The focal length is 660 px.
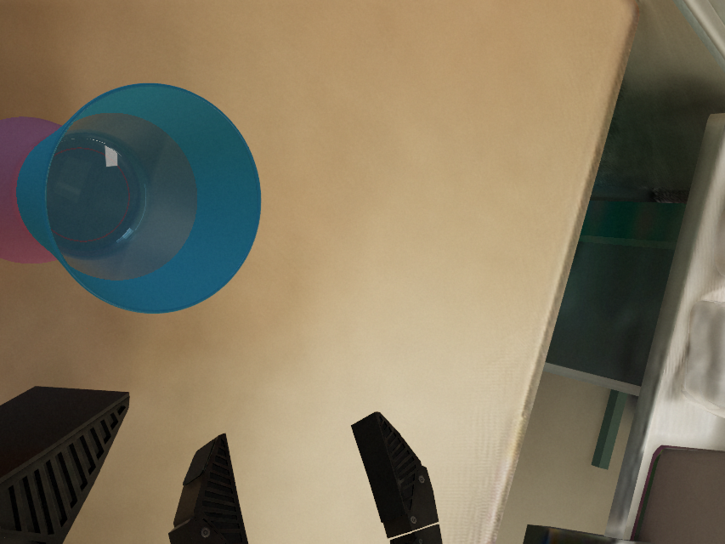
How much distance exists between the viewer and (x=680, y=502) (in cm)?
104.7

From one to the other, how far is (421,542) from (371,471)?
0.176ft

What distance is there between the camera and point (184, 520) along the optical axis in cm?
33.2

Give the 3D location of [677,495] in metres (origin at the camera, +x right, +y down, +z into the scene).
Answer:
(0.491, 0.348, 1.037)

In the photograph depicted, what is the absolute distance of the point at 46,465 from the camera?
143 mm

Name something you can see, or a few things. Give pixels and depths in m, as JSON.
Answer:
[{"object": "blue cup", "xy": [189, 197], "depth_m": 0.272}]

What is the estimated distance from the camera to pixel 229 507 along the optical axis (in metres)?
0.34

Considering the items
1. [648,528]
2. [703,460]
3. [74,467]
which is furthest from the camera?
[703,460]

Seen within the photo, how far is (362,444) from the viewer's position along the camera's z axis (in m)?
0.43

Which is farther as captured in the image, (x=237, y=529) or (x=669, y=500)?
(x=669, y=500)

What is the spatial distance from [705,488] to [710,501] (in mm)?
39

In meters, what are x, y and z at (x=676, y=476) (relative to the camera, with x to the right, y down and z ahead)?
(0.483, 0.315, 1.025)

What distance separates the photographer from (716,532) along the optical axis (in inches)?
45.65

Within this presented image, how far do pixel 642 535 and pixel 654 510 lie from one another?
1.71 inches

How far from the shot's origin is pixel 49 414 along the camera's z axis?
161 millimetres

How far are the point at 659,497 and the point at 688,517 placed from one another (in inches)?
5.01

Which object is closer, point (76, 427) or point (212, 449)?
point (76, 427)

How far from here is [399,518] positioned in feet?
1.34
